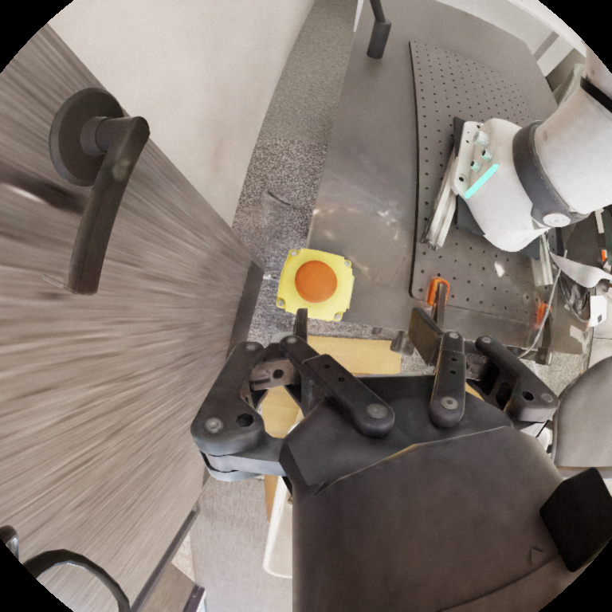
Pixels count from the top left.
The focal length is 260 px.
Input: State whether the emergency stop button at (309, 287) appears left or right of the gripper. Answer in JSON.
Output: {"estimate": "left"}
Input: State whether point (141, 416) appears left or right of the gripper. Answer in JSON.
Output: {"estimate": "left"}
Input: State whether the clamp at (441, 300) appears left or right of the gripper. Answer in JSON.
Output: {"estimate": "right"}
Input: State whether point (371, 283) appears left or right of the gripper. Answer in JSON.
Output: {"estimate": "right"}
Input: State whether point (365, 247) appears left or right of the gripper. Answer in JSON.
Output: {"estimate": "right"}
Input: If we only count the gripper's forward direction, how far is the emergency stop button at (309, 287) from the fingertips, in inches? No need to be exact. Answer in JSON.
Output: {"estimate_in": 3}
Input: What's the image-vertical offset of point (141, 416) from the gripper's line in the wrist camera, in inches? No need to be exact. Answer in JSON. Positive means up.
Output: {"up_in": -9}
